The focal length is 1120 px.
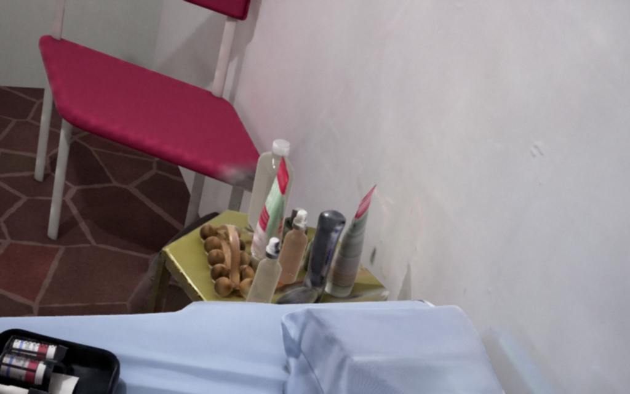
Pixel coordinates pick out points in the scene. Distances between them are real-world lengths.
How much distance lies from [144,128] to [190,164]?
0.142 m

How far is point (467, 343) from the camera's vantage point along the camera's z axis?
1279 millimetres

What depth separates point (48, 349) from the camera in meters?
1.251

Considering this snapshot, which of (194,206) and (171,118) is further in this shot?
(194,206)

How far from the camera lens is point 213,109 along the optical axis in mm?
2642

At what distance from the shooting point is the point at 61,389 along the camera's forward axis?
1.239 meters

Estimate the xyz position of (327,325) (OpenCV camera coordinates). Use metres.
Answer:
(0.014, 0.144, 1.260)

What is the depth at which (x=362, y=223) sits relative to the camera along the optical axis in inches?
70.10

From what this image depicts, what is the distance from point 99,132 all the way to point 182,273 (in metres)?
0.764

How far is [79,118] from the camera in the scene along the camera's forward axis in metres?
2.478

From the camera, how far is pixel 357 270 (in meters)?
1.837

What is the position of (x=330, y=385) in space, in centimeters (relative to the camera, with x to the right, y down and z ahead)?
(1.7, 21.2, 125.8)

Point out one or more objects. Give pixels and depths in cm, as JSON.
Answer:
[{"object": "translucent bottle", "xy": [268, 277], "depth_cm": 173.2}, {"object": "black kit case", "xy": [82, 364], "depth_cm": 128.8}, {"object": "red chair", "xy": [148, 104], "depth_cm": 258.9}, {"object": "wooden roller massager", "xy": [239, 269], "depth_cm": 179.4}, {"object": "dark grey bottle", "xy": [317, 266], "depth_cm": 177.7}]

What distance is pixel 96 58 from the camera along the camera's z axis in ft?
8.962

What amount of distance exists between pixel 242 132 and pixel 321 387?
1357 millimetres

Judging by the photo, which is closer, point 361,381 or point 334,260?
point 361,381

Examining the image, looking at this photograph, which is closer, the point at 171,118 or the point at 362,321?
the point at 362,321

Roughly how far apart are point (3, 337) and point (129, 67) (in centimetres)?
154.3
